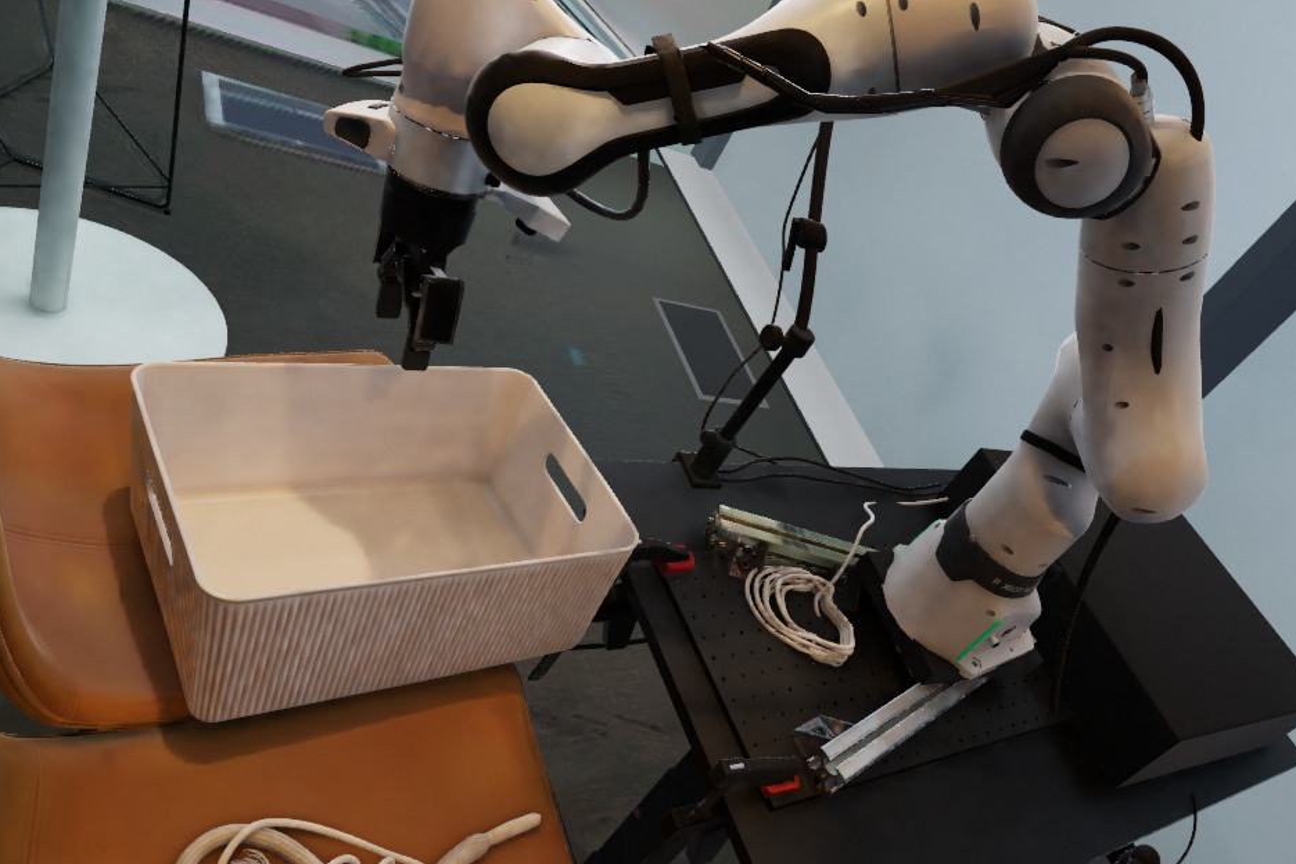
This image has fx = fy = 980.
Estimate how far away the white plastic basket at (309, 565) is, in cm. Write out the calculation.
Actual size ≈ 32.7 cm
Edges: (353, 363), (416, 682)
Size in the image = √((416 - 353)² + (682 - 363)²) = 325 px
Depth = focal length · actual size / size in the image = 980 · 32.7 / 325 = 98.6 cm
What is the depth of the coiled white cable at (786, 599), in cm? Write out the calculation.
Actual size ≈ 14.1 cm
Edges: (747, 577), (855, 640)
Size in the image = √((855 - 747)² + (640 - 577)²) = 125 px
Depth = focal length · actual size / size in the image = 980 · 14.1 / 125 = 110.5 cm
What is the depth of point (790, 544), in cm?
114.6
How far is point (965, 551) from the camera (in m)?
1.05
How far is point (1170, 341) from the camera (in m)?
0.86
